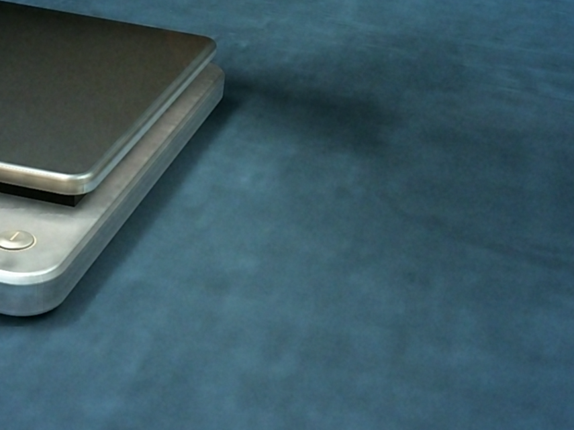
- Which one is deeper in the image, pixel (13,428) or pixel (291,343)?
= pixel (291,343)
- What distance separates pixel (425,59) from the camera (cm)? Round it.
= 34
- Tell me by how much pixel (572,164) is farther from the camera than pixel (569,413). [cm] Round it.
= 10
